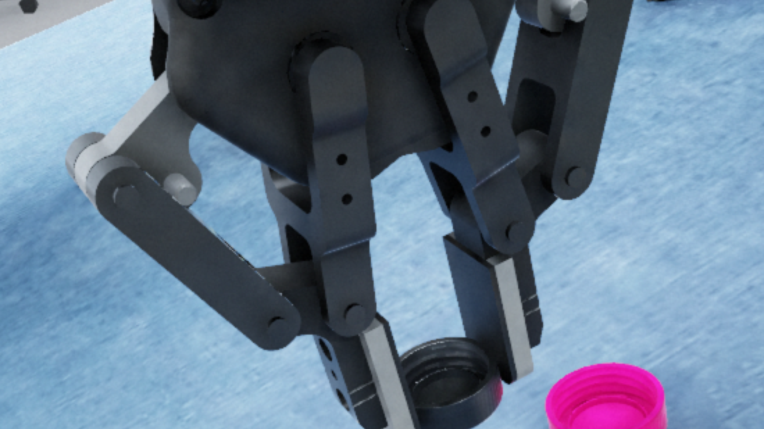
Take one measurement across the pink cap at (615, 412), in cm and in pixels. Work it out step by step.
True span ~ 3.2 cm
Edge pixels: (548, 426), (665, 403)
Span in the image = sqrt((665 - 548)**2 + (426 - 403)**2) = 119 px
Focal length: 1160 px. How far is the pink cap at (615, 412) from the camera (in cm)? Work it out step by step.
Depth = focal length * true span / span in the image = 1160 * 3.2 / 119 = 31.2 cm
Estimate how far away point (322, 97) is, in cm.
22.8
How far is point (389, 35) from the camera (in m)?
0.238
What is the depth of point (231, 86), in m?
0.228
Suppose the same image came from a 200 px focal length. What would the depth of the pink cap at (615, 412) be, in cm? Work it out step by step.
Depth = focal length * true span / span in the image = 200 * 3.2 / 119 = 5.4 cm
